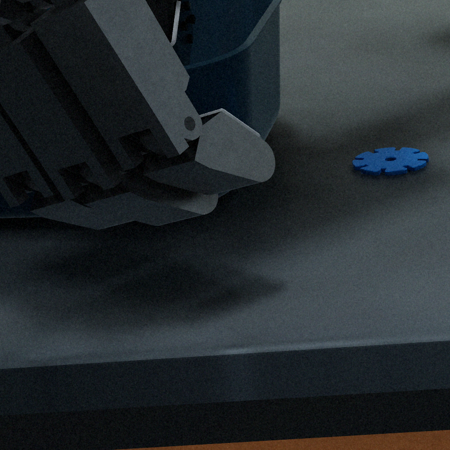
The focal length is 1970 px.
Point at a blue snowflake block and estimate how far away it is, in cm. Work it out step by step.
Position in the image: (388, 164)
Edge pixels: (351, 161), (428, 161)
Apparent size = 428 - 351 = 77 px
Real size ≈ 3.2 cm
Distance from the camera = focal length × real size / apparent size = 1970 × 3.2 / 77 = 81.9 cm
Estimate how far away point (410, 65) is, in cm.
97.0
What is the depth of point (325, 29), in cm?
105.3
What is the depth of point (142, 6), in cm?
67.0
